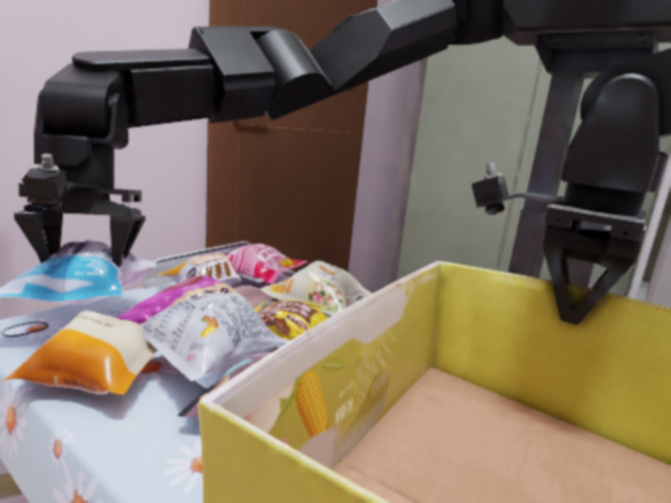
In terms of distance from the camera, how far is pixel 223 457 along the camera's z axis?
7.44 inches

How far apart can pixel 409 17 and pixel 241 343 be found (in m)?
0.548

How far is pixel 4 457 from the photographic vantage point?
0.391 m

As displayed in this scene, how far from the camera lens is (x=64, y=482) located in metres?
0.326

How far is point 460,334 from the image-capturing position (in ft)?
1.445

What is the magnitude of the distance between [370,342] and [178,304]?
19.4 cm

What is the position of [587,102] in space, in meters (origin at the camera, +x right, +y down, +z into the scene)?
(0.191, -0.113, 0.335)

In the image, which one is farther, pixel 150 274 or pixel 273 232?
pixel 273 232

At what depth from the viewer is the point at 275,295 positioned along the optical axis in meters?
0.563

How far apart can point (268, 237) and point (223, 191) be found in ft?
0.865

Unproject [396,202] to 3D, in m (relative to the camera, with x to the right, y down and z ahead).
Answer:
(0.313, -0.253, 2.271)

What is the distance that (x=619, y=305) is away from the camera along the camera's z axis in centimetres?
37.0

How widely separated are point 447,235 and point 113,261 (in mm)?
1464

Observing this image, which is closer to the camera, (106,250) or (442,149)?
(106,250)

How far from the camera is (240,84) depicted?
568 millimetres

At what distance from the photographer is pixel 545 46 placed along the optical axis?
0.726m

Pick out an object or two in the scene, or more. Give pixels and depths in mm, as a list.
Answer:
- yellow-green cardboard box [485, 329]: 428 mm
- pink candy bag [245, 261]: 659 mm
- grey white snack bag [201, 353]: 370 mm

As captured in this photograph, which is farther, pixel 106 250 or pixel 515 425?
pixel 106 250
